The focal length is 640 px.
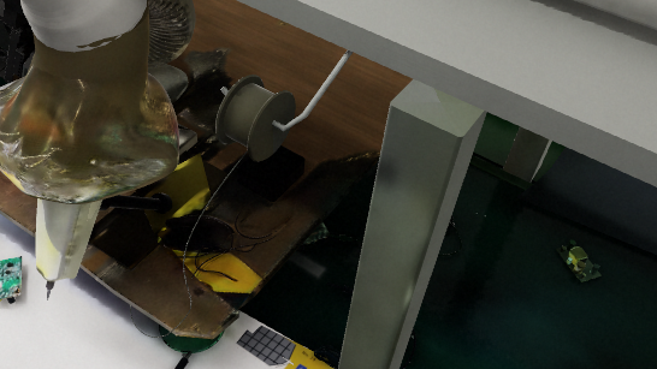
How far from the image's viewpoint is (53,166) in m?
0.535

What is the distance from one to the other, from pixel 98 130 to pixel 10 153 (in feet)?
0.258

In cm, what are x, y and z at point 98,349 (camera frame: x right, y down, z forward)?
(-26.3, 18.8, 73.3)

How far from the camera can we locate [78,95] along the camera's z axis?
20.88 inches

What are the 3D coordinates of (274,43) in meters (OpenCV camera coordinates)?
(-0.087, -0.228, 1.032)

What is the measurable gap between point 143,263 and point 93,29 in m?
0.308

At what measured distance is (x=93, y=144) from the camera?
21.22 inches

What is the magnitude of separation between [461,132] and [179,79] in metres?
0.641

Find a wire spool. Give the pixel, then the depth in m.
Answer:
[243,125], 0.427 m

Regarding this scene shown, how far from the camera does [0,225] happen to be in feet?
2.756

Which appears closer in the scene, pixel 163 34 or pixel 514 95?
pixel 514 95

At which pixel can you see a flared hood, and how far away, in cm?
(128, 143), 54.9 cm

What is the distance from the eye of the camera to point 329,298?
32.05 inches

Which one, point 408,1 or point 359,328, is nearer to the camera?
point 408,1

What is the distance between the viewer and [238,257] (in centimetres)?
73.4

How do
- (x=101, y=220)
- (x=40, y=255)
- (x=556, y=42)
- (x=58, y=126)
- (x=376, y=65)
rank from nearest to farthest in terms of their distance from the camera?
(x=556, y=42)
(x=58, y=126)
(x=40, y=255)
(x=101, y=220)
(x=376, y=65)

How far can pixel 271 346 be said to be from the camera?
0.754 meters

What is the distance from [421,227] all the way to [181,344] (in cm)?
41.8

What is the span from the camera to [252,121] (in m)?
0.424
